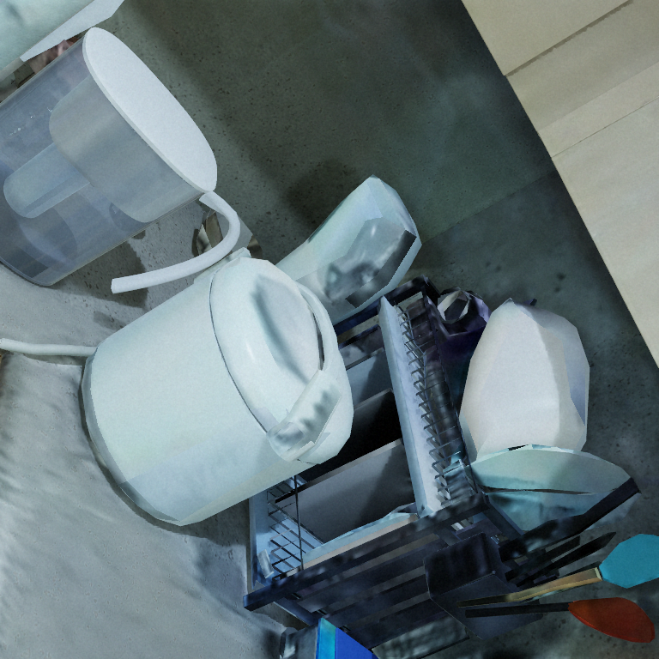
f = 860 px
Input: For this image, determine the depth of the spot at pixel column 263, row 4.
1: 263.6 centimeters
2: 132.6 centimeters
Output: 2
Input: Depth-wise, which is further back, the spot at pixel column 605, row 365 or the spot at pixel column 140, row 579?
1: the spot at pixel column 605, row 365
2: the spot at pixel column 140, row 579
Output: 1
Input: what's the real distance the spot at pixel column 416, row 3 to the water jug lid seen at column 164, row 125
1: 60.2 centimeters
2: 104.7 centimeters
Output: 1
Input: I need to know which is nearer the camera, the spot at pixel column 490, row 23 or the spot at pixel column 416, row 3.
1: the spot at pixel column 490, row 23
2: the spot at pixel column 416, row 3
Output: 1
